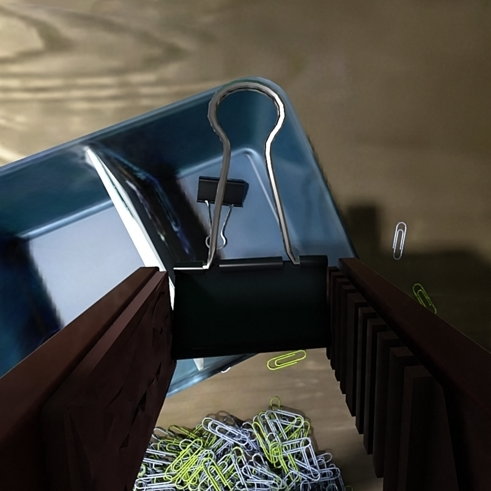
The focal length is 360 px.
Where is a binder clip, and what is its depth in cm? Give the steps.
Location: (270, 304)
Opposite edges: (237, 80), (251, 353)
Apparent size = √((251 − 237)² + (353 − 80)²) = 273 px
True size ≈ 5.4 cm
Depth = focal length × true size / apparent size = 360 × 5.4 / 273 = 7.1 cm
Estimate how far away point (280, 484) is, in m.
0.260
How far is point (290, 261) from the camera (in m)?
0.081
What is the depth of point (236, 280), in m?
0.078
